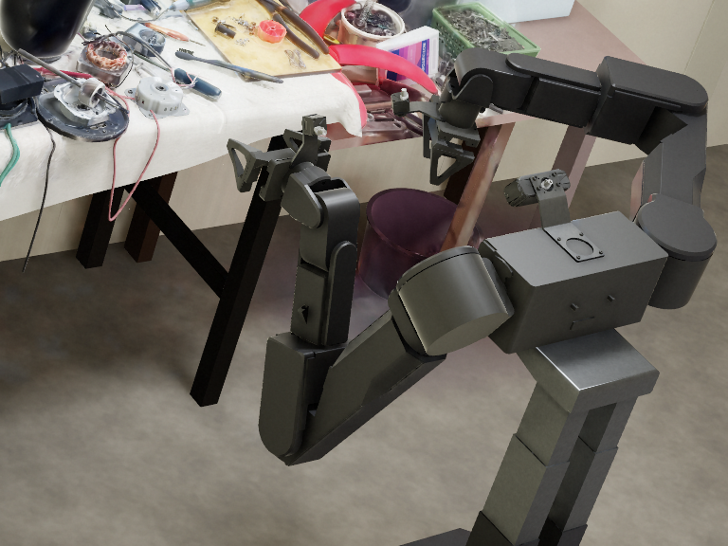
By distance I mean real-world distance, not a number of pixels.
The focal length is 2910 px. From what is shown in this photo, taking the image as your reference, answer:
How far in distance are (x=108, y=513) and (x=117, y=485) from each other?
7.6 cm

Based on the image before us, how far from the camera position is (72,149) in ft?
14.530

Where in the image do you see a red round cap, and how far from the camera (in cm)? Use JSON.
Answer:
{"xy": [277, 31], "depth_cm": 479.9}

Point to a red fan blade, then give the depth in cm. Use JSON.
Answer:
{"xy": [383, 61], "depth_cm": 501.9}

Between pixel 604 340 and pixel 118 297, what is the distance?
1501 millimetres

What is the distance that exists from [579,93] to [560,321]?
0.516 meters

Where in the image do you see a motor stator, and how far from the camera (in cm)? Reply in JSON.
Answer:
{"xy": [106, 54], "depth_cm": 458.7}

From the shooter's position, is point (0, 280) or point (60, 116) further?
point (0, 280)

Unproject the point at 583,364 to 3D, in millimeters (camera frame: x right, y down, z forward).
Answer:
(298, 124, 3955)

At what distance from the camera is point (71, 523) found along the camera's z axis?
475.6 cm

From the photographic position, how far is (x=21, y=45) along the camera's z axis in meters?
4.528

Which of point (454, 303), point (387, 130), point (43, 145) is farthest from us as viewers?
point (387, 130)

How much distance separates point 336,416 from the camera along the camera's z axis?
4023 millimetres

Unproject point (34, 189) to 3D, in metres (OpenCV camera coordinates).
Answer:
(-0.502, -0.128, 4.431)

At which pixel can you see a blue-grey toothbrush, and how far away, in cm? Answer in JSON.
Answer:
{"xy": [263, 76], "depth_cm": 467.4}

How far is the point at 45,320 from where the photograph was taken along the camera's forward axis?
16.992 ft

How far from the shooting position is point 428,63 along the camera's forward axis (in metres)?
5.140

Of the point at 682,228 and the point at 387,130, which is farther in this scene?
the point at 387,130

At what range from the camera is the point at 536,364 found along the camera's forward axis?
3.956 metres

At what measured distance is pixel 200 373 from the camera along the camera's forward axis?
5087 millimetres

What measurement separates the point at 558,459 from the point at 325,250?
1.412 ft
